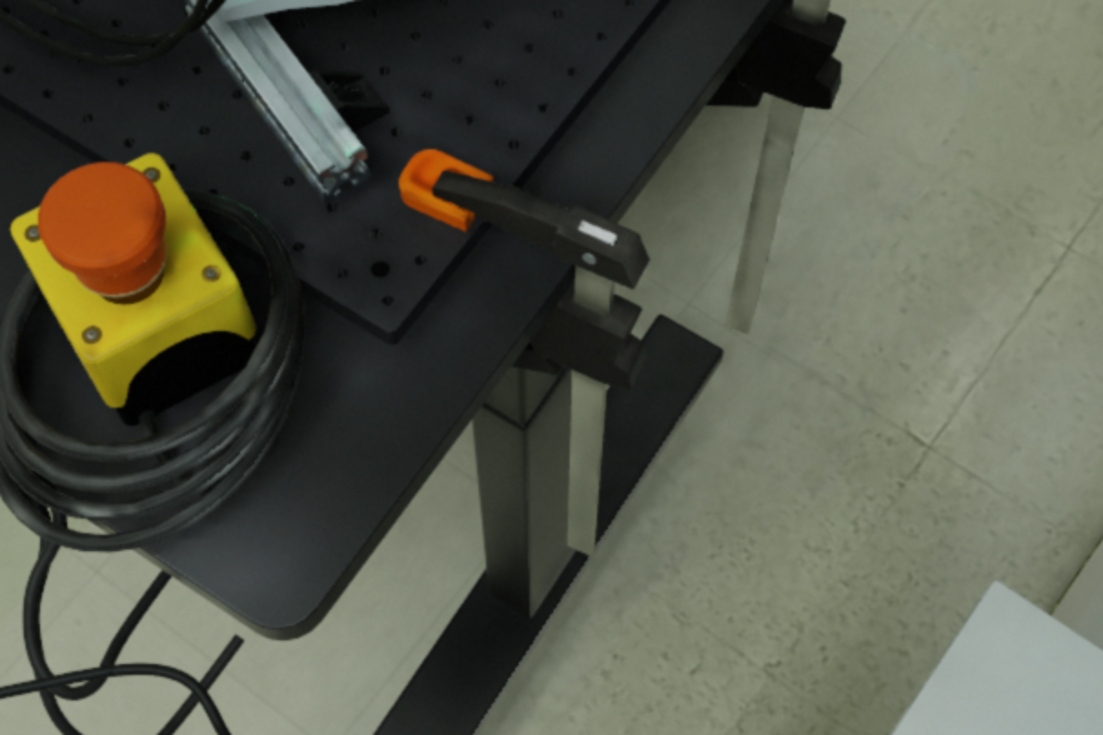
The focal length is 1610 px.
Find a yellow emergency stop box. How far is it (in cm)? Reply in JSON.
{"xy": [192, 332], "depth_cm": 67.4}
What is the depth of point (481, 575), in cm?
154.6
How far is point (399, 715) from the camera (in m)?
1.487
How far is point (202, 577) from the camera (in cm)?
68.7
